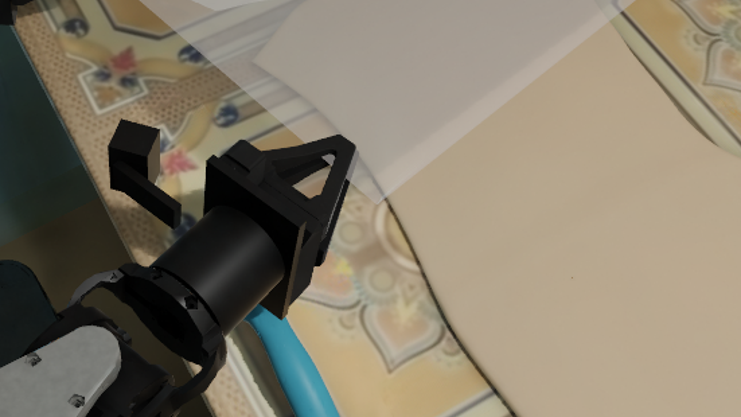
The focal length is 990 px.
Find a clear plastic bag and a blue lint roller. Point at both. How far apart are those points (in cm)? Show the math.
Clear plastic bag: at (443, 22), depth ≈ 70.0 cm
Blue lint roller: at (309, 384), depth ≈ 62.8 cm
Difference across the image ≈ 25.8 cm
Depth difference = 70.0 - 62.8 = 7.2 cm
Straight-line distance = √(difference across the image² + depth difference²) = √(25.8² + 7.2²) = 26.8 cm
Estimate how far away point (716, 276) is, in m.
0.70
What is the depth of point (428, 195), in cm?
73.2
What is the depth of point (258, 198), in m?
0.53
